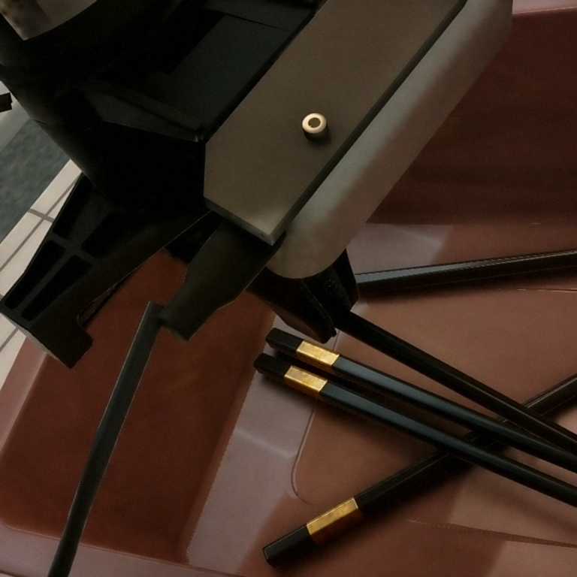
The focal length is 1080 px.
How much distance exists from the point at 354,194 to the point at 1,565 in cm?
17.1

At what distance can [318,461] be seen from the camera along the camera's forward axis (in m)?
0.400

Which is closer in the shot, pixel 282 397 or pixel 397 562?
pixel 397 562

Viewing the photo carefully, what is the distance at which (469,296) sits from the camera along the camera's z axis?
414 mm

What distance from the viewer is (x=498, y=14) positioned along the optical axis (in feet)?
0.789

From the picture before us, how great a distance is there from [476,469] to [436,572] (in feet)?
0.127

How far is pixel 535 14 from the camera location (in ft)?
1.180

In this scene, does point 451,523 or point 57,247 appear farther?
point 451,523

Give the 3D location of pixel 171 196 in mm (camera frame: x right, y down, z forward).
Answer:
(-30, -23, 274)

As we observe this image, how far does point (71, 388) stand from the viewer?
371 millimetres

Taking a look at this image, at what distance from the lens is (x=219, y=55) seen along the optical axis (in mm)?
240

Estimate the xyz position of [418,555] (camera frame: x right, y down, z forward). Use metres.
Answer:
(0.043, 0.089, 0.361)

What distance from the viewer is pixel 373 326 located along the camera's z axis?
0.343 m

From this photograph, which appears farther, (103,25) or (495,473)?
(495,473)

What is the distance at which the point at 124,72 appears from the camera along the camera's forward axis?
0.247m

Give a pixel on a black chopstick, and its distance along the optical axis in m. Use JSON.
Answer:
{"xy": [291, 549], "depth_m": 0.374}

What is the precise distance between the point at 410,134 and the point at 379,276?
19.4 cm

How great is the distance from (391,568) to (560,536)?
0.057 meters
